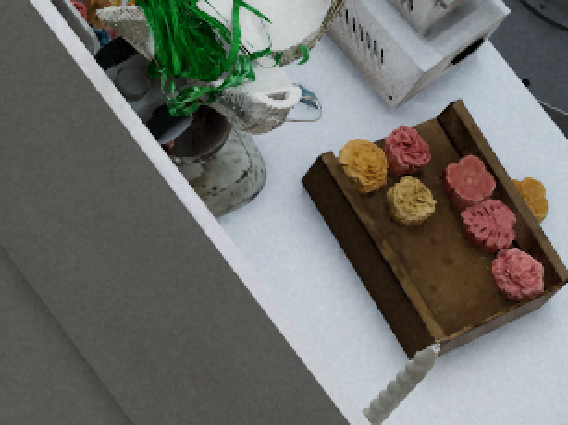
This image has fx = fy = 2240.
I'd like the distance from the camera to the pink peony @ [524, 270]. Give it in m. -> about 2.28 m
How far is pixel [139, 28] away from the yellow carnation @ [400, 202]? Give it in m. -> about 0.44 m
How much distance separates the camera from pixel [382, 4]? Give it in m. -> about 2.33 m
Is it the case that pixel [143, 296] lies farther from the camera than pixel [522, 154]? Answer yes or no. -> no
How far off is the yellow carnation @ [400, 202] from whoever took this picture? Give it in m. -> about 2.26 m
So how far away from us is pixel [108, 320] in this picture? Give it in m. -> about 2.11 m
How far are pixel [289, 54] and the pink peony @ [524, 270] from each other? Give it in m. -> about 0.39 m
